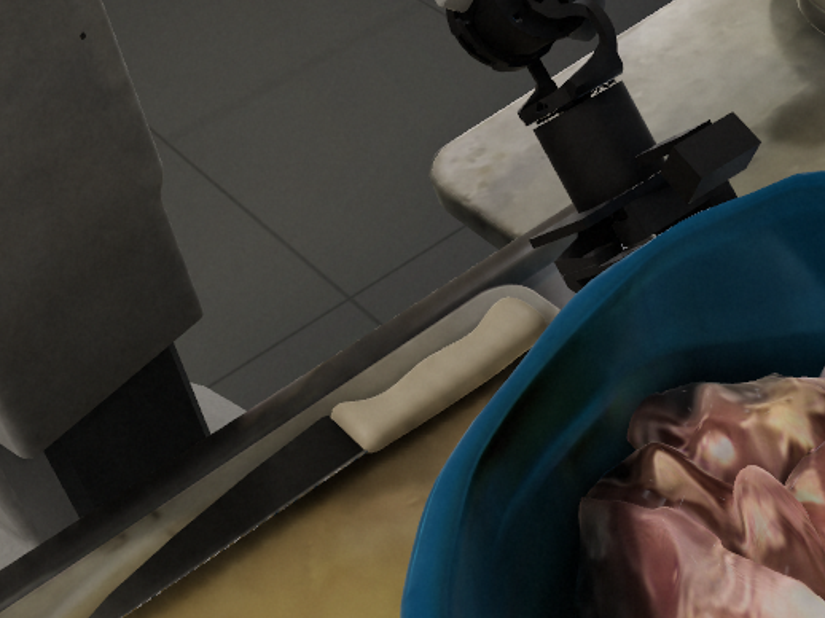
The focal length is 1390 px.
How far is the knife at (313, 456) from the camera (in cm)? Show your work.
Real size ≈ 26.7 cm
Edge pixels: (126, 578), (538, 311)
Size in the image = √((538 - 126)² + (578 - 311)²) = 491 px
Depth = focal length · real size / size in the image = 1390 · 26.7 / 491 = 75.6 cm
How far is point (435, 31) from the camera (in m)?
2.694
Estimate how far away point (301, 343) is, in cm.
210.3
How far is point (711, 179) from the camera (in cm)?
68.8
